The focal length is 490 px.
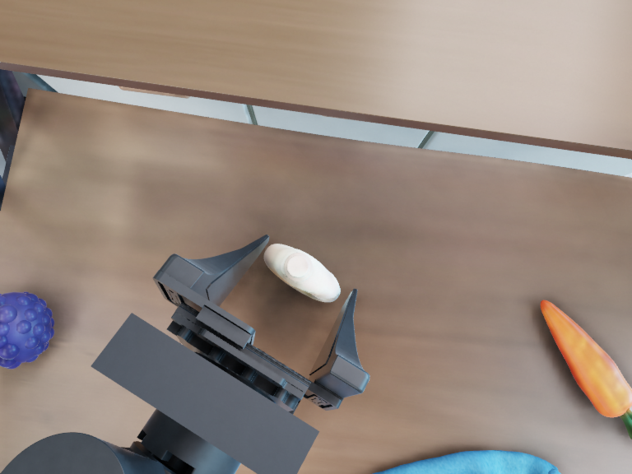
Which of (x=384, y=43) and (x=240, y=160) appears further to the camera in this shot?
(x=240, y=160)

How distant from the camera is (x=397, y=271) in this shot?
398 millimetres

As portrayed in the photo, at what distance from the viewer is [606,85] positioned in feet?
0.966

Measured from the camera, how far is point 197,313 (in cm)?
25.7

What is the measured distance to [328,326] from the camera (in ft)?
1.285

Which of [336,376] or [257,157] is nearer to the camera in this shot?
[336,376]

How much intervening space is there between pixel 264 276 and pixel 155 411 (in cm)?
15.2

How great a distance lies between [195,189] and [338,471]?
25.1 centimetres

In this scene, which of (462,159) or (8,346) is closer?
(8,346)

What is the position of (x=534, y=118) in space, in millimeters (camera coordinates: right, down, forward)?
(131, -71, 292)

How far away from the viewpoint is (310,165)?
40.9 cm

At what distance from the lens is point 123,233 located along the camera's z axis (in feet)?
1.311

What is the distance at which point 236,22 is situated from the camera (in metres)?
0.300

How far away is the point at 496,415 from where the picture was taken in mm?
384

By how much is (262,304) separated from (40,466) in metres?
0.218

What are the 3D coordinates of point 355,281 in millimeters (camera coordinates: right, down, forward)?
(32, 36, 396)
